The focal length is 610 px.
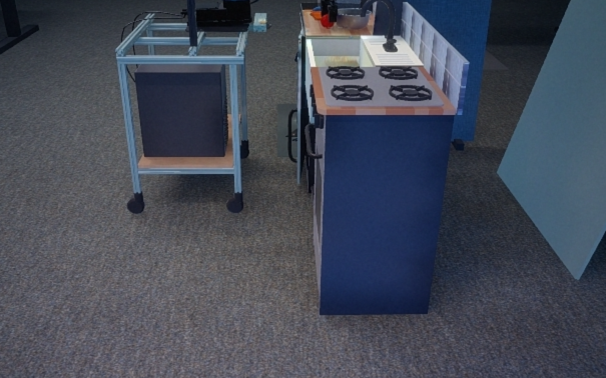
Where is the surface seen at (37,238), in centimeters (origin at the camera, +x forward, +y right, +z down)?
(175.7, -76.7, 14.3)

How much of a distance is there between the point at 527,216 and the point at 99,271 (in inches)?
50.54

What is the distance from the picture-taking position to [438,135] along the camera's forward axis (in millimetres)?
1261

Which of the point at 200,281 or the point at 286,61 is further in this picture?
the point at 286,61

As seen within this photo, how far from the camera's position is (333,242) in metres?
1.371

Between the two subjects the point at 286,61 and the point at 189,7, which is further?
the point at 286,61

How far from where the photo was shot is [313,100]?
1414mm

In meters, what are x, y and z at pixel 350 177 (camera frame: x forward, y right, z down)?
(1.298, 0.100, -0.024)

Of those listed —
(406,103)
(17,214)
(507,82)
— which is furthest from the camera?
(507,82)

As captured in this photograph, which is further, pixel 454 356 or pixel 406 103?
pixel 454 356

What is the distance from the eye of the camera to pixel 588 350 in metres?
1.368

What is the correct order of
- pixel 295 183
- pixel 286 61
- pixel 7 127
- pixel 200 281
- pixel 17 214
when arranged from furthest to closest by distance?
pixel 286 61, pixel 7 127, pixel 295 183, pixel 17 214, pixel 200 281

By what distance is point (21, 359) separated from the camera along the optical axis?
1317mm

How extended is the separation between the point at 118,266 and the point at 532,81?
242.8 cm

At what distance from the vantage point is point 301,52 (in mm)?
1853

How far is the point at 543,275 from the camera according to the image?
162.6 cm

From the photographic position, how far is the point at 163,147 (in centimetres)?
184.3

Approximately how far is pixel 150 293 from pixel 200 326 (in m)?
0.191

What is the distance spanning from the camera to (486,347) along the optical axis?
1372mm

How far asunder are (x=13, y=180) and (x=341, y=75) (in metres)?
1.297

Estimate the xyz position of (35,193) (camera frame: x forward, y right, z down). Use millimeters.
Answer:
(2005, -882, 15)

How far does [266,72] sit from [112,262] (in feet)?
6.094

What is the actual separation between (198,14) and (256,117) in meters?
0.854
